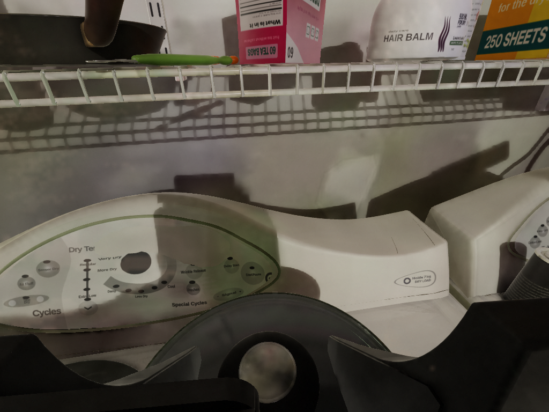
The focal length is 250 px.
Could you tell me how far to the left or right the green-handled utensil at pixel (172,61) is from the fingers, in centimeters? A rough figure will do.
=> 8 cm to the left or so.
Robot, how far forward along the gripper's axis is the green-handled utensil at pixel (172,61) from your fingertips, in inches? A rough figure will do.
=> Approximately 6 in.
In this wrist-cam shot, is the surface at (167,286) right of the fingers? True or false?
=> false
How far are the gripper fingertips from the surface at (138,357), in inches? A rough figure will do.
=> Looks like 10 in.
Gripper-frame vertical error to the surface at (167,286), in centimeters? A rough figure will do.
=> You'd move 8 cm down.
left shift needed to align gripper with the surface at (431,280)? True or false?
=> false
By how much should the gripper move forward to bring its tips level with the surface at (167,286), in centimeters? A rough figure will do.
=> 16 cm or so.
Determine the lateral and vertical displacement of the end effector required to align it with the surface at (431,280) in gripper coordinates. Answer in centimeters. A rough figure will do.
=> It's 25 cm to the right and 11 cm down.
